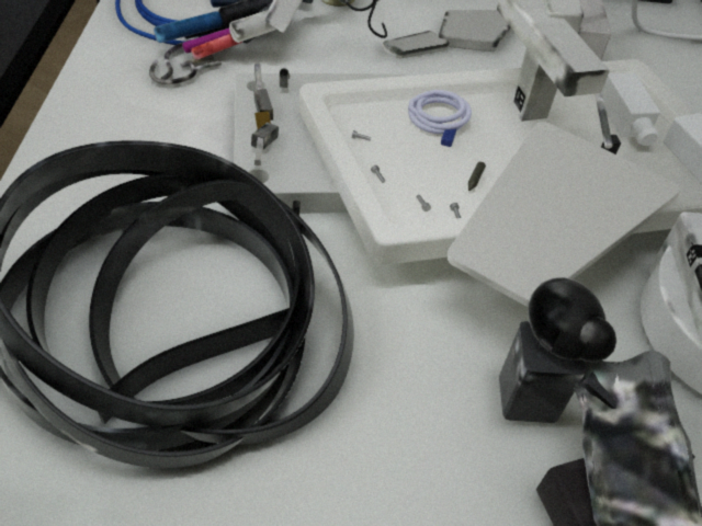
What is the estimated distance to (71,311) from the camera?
54.1cm

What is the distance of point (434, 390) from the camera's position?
52.0 cm

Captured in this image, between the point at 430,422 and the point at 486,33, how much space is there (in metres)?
0.466

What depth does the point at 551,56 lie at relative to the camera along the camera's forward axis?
1.947ft

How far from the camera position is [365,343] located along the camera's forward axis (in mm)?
542

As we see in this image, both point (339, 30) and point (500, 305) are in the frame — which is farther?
point (339, 30)

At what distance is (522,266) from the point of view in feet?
1.692

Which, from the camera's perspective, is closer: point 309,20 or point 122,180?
point 122,180

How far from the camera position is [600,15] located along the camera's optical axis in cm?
75.0

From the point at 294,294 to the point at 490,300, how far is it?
0.524 feet

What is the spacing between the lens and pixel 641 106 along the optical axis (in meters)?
0.645

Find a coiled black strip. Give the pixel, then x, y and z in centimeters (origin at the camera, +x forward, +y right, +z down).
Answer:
[202,455], at (45.7, -9.1, 11.8)

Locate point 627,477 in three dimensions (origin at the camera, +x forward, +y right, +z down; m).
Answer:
(0.423, 0.157, 0.122)

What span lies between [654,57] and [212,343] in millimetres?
594

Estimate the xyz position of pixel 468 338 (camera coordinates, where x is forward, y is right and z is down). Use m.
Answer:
(0.552, 0.087, 0.055)

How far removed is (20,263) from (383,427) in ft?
0.930

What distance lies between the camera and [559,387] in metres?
0.472

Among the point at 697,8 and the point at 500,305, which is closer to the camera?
the point at 500,305
